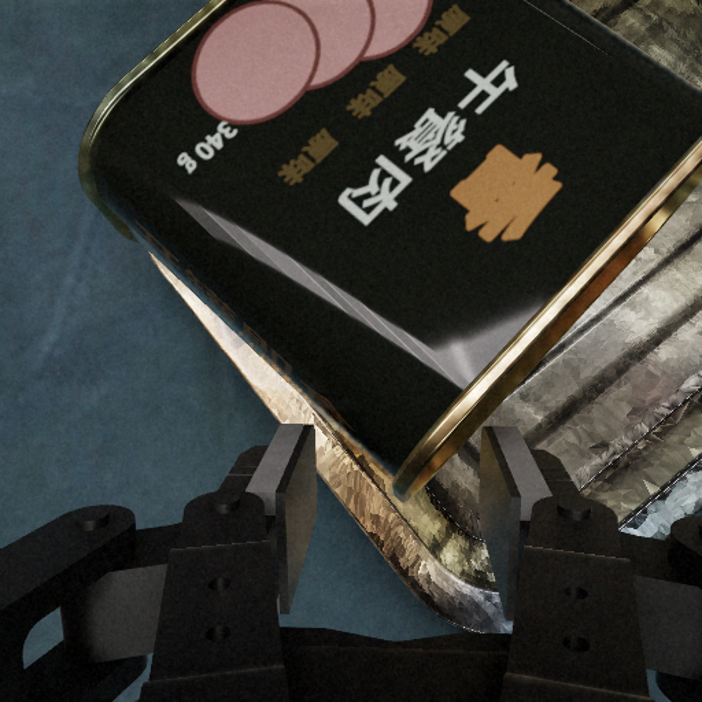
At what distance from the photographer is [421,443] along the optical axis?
118 mm

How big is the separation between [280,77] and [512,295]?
0.060 metres

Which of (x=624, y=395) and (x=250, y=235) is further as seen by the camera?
(x=624, y=395)

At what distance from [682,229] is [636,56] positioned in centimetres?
11.4

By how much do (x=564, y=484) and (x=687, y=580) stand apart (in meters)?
0.032

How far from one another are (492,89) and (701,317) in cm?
13.3

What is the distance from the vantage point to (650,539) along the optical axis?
0.109 meters

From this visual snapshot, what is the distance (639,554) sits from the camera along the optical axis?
0.342 ft

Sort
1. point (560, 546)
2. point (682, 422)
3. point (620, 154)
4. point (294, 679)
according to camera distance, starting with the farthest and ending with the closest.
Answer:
point (682, 422) → point (620, 154) → point (560, 546) → point (294, 679)

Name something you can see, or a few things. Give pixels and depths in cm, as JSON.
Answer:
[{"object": "black luncheon meat can", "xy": [435, 184], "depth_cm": 12.8}]

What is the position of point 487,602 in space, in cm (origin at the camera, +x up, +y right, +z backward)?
(-7.0, 3.8, -20.1)

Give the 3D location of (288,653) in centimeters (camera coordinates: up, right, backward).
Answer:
(-3.2, -0.7, -7.7)

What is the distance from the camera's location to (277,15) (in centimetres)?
14.0

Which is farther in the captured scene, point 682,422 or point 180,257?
point 682,422

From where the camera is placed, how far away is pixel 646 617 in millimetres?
100

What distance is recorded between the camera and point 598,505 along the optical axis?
4.28 inches

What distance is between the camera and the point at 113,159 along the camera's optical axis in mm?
139

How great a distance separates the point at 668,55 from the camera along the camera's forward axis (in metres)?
0.245
